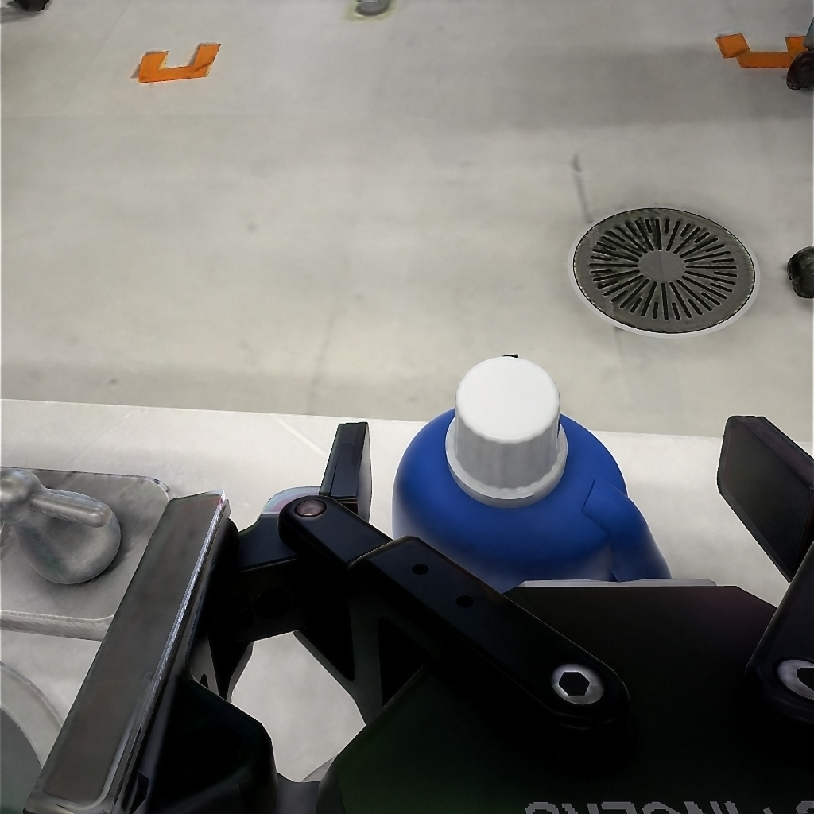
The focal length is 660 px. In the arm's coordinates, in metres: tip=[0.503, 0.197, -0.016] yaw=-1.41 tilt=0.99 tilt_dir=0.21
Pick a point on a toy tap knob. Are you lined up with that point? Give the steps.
Toy tap knob: at (63, 551)
Going straight down, the gripper lands at: (532, 458)
Gap right in the picture ≈ -0.147 m
Gap up in the picture ≈ -0.015 m
Picture right, in the arm's axes = (cos(yaw), sin(yaw)) = (cos(-1.41), sin(-1.41)) = (0.160, -0.987)
Picture up, in the arm's axes = (-sin(yaw), cos(yaw)) = (0.987, 0.160)
Move = gap right × picture right + gap up × picture up = -0.147 × (0.160, -0.987) + (-0.015) × (0.987, 0.160) = (-0.038, 0.143) m
Goal = tip + move = (0.503, 0.197) + (-0.038, 0.143) = (0.465, 0.340) m
Length of the move = √((-0.038)² + 0.143²) = 0.148 m
Lined up (within 0.02 m)? 0.148 ≥ 0.02, so no
